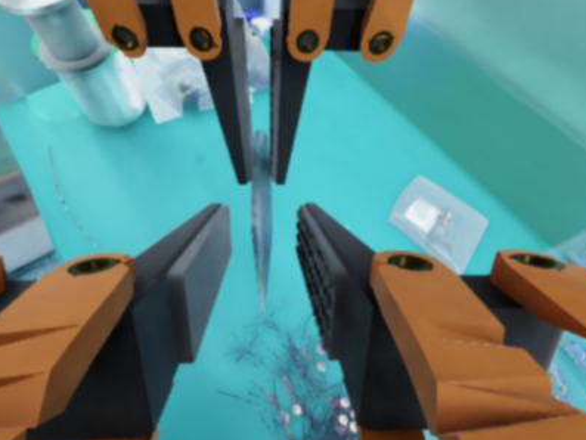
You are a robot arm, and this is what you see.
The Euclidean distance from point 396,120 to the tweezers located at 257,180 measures 0.210 meters.
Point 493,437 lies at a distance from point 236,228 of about 0.218 meters.
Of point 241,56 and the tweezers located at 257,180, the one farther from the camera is the tweezers located at 257,180.
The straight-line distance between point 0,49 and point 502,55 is 0.552 meters.
